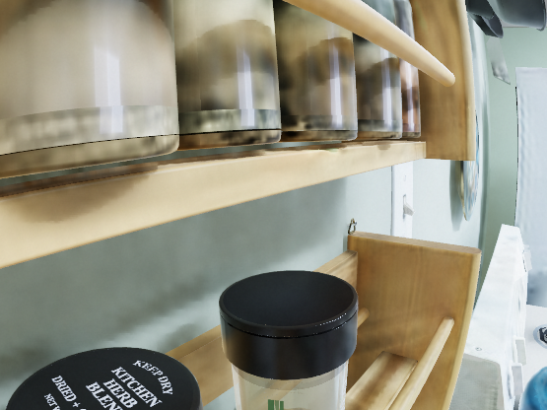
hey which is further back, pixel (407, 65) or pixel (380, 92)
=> Pixel (407, 65).
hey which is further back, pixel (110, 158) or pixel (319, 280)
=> Pixel (319, 280).
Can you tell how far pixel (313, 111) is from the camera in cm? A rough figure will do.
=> 11cm.
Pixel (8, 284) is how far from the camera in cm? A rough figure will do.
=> 9cm.
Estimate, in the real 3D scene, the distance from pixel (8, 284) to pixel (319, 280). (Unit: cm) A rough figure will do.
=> 11cm.
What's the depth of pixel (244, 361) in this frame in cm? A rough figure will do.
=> 11cm.
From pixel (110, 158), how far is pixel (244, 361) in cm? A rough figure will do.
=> 9cm.
